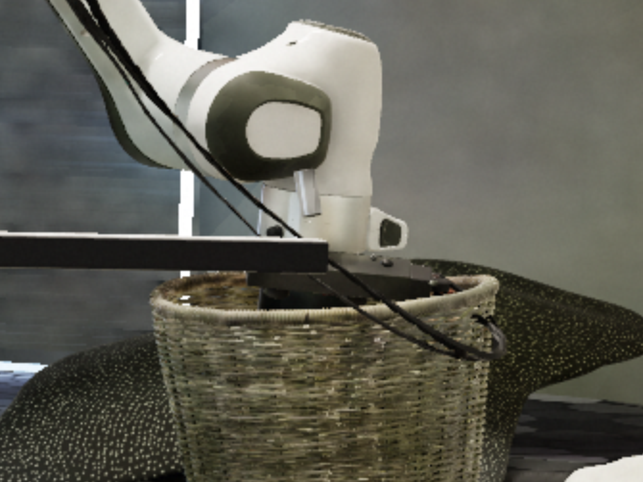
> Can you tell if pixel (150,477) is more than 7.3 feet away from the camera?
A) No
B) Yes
B)
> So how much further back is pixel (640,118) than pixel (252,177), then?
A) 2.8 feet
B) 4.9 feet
B)
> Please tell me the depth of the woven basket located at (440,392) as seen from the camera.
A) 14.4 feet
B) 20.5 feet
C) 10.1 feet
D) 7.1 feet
A)
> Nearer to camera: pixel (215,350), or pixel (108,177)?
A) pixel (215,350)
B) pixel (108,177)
A)
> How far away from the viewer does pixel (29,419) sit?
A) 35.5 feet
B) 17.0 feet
B)
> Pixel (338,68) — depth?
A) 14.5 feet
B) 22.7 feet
A)
